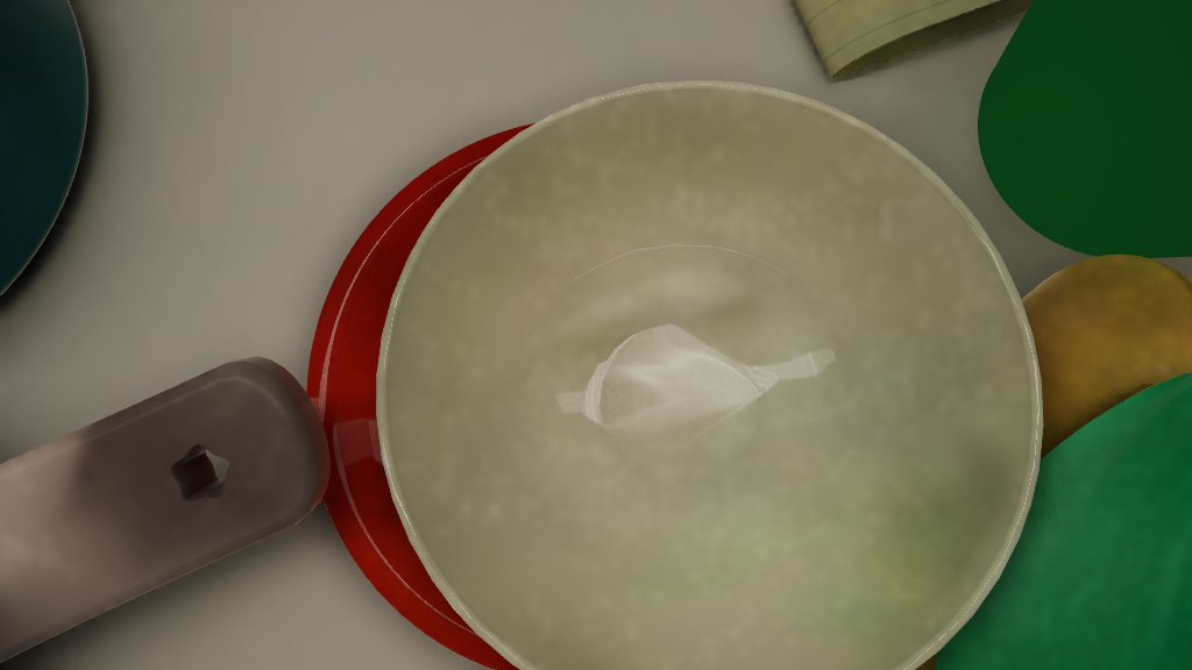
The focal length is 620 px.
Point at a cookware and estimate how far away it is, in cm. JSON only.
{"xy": [61, 548], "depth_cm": 7.8}
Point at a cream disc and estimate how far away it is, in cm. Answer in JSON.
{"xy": [619, 327], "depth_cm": 11.2}
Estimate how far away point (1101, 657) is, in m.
0.073
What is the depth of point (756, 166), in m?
0.096
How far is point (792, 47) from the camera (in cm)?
12.7
